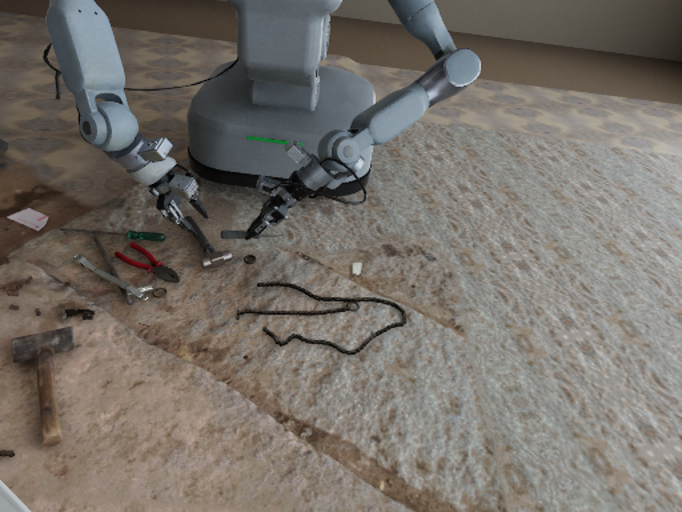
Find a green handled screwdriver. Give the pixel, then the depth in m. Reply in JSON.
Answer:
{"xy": [151, 238], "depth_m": 1.381}

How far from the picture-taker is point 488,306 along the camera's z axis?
136.4 centimetres

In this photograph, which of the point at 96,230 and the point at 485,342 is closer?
the point at 485,342

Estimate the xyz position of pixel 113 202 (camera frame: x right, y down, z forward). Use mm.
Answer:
(-674, -160, 1530)

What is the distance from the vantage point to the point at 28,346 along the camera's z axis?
3.220 ft

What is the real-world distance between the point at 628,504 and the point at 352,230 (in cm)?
94.2

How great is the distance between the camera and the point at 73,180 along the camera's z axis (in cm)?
168.7

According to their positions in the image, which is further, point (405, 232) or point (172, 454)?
point (405, 232)

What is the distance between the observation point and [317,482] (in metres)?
0.912

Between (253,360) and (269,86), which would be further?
(269,86)

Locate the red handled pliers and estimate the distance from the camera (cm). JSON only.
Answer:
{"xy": [169, 276], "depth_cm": 128.2}

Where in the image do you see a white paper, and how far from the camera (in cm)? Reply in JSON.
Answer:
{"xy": [27, 216], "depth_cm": 151.6}

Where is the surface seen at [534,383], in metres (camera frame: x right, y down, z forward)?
(0.445, 0.292, 1.184)

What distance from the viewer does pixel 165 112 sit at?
2.144 meters

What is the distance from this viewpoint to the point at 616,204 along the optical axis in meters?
1.885

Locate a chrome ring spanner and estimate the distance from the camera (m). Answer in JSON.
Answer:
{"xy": [88, 264], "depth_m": 1.286}

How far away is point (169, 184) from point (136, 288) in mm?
292

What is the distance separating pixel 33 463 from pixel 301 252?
0.782 metres

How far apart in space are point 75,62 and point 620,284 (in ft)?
4.886

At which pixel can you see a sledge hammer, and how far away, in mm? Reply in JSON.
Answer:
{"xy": [40, 346], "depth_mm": 989}

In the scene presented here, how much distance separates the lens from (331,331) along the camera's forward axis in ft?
3.980

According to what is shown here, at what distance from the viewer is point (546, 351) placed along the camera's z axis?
4.154 feet
